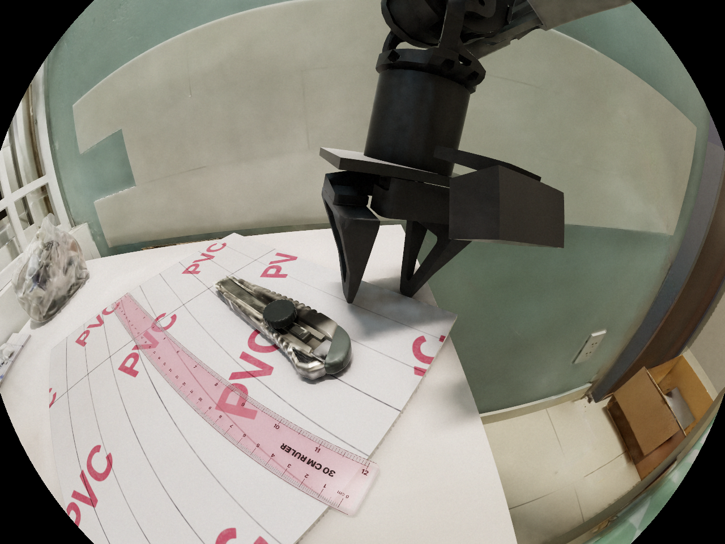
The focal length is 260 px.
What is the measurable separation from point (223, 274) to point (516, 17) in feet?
1.11

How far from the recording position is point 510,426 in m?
0.72

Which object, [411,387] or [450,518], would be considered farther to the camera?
[411,387]

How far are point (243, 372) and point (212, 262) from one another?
17.1 centimetres

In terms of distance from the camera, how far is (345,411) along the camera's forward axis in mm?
126

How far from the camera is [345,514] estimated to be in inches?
3.23

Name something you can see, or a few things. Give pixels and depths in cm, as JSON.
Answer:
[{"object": "white board", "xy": [162, 461], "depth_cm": 8.8}, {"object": "pink plastic ruler", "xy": [332, 470], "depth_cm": 9.6}]

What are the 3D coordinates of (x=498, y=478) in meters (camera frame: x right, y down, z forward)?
(0.066, 0.101, 0.088)

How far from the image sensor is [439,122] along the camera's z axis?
0.388ft

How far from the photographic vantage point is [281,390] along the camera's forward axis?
137 millimetres

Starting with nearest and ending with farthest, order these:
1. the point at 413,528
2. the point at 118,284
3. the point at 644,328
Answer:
the point at 413,528 < the point at 118,284 < the point at 644,328

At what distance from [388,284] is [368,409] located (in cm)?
12.0

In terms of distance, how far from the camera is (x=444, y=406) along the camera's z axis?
0.13 meters

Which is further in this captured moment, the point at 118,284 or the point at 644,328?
the point at 644,328

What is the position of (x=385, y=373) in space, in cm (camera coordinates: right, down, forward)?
(1.3, 5.9, 14.6)

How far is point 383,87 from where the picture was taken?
0.12 m

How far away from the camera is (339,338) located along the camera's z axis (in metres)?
0.15

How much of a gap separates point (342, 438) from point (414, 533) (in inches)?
2.38
